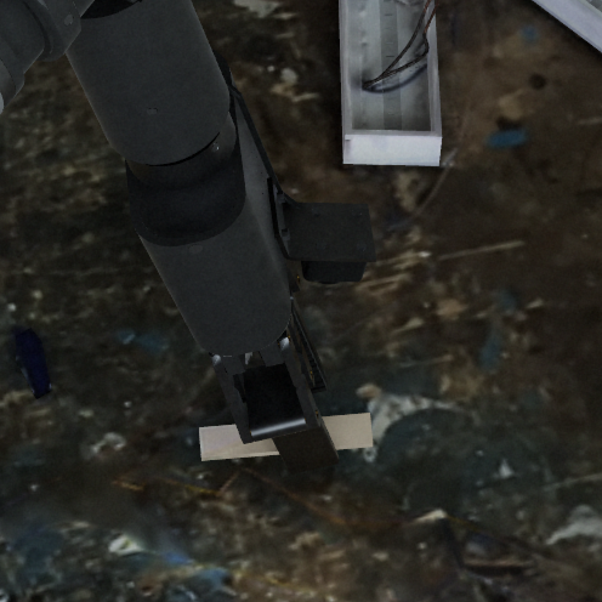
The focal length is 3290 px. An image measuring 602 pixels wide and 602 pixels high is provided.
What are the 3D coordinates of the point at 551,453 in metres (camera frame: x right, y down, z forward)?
(0.107, 0.065, 1.404)

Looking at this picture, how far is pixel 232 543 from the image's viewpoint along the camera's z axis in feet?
4.51

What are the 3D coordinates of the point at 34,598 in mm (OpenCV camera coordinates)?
(-109, 123, 1356)

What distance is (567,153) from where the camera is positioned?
4.911 feet

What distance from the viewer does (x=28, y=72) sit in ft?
4.96

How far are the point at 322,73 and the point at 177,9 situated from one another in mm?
378

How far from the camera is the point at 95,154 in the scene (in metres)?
1.49

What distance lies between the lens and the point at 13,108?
1501 millimetres

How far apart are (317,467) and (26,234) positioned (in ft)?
0.60

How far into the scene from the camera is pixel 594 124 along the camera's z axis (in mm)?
1507

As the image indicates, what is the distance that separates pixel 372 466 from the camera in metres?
1.40

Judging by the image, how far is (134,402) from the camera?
1412mm

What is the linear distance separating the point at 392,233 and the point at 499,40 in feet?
0.41
